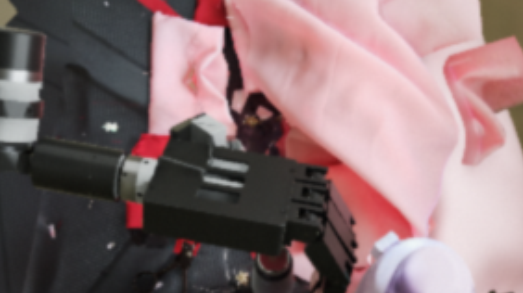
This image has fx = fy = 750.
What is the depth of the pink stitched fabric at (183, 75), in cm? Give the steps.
True size ≈ 10.5 cm
Edge pixels: (152, 74), (228, 77)
Size in the image = sqrt((228 - 152)^2 + (77 - 74)^2) = 76 px
Distance = focal length * true size / size in the image = 750 * 10.5 / 76 = 103.6 cm
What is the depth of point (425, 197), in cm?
79.7
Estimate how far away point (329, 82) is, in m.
0.853
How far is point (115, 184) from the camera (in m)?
0.718
